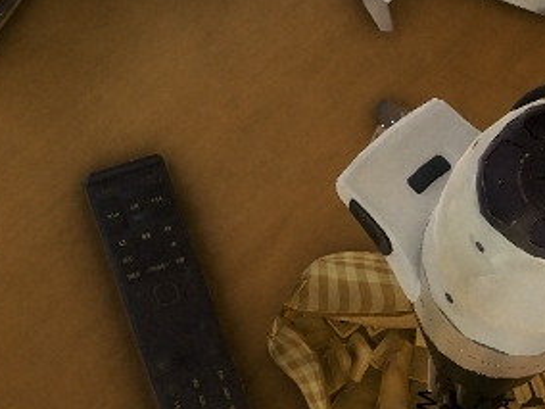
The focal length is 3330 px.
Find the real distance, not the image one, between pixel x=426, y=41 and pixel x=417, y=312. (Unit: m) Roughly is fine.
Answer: About 0.3 m.
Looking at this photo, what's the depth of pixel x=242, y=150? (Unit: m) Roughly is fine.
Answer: The camera is 1.8 m from pixel x=242, y=150.
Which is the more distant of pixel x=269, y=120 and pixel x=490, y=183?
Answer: The farther one is pixel x=269, y=120.
